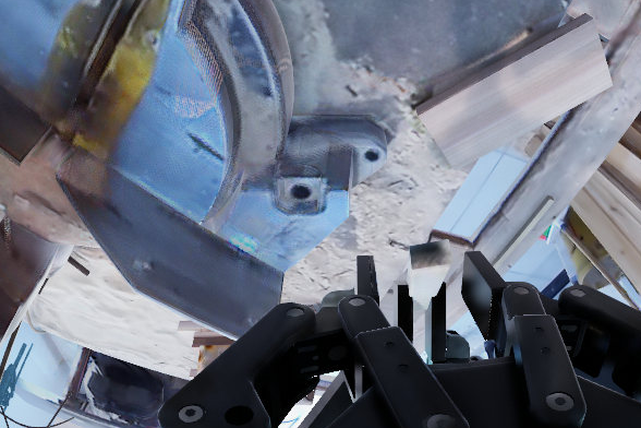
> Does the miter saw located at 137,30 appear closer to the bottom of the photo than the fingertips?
No
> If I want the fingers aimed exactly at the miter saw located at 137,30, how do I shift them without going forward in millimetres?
left: 159, up: 118
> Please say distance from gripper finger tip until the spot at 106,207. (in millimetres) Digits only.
227
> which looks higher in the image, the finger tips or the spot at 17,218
The spot at 17,218
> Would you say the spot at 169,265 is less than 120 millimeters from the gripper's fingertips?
No
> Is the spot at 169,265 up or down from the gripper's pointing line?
down
